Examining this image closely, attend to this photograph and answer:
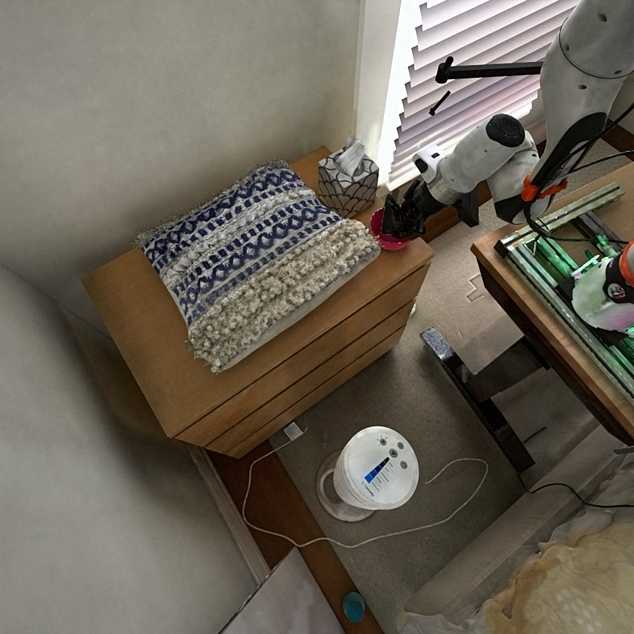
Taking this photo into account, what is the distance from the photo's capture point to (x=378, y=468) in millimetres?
599

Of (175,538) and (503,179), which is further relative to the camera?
(175,538)

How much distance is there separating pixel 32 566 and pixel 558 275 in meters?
1.128

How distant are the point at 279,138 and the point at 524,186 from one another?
2.275 feet

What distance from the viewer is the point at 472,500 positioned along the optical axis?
1.457 m

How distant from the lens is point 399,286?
1.046m

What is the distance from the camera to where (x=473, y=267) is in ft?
6.132

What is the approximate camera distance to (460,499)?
1459 millimetres

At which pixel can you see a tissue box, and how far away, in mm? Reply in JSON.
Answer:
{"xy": [340, 196], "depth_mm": 978}

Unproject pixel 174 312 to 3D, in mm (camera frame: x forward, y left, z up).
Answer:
(951, 345, 11)

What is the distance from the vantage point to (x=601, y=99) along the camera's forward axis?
53.5 cm

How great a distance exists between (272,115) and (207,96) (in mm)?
197

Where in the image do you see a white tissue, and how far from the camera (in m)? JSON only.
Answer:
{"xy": [353, 144], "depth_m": 0.950}

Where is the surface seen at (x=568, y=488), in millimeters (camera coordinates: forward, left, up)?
(1114, -717, -489)

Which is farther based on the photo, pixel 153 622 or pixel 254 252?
pixel 254 252

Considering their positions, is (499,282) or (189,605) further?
(499,282)

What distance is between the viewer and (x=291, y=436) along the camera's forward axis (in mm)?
1548

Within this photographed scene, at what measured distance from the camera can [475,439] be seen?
1.546 metres

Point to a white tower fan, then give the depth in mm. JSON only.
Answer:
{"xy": [376, 454], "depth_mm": 612}

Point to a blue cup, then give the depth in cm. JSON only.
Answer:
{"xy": [355, 599], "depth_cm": 127.5}

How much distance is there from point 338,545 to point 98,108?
4.849 feet
